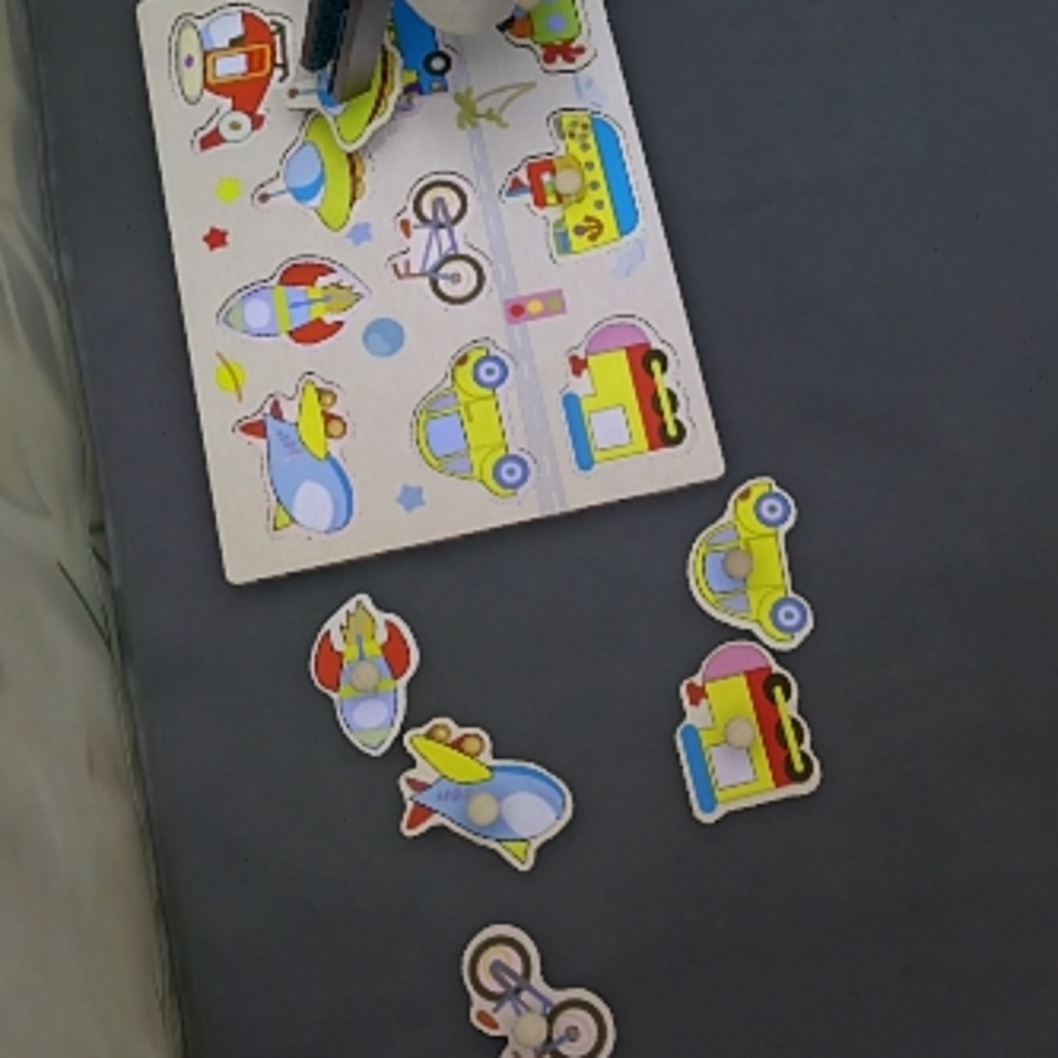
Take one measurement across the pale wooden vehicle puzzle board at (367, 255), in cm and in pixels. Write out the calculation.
Real span ≈ 22.2 cm
Edge pixels: (181, 296), (654, 193)
Span in the image = sqrt((654 - 181)^2 + (296 - 193)^2) = 484 px
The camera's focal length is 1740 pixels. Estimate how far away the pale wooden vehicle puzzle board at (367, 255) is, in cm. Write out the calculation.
Distance = focal length * real span / span in the image = 1740 * 22.2 / 484 = 79.8 cm
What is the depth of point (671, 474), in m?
0.772
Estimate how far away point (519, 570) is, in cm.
76.2
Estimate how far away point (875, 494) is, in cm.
77.8
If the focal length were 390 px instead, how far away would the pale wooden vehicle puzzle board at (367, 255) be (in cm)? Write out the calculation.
Distance = focal length * real span / span in the image = 390 * 22.2 / 484 = 17.9 cm
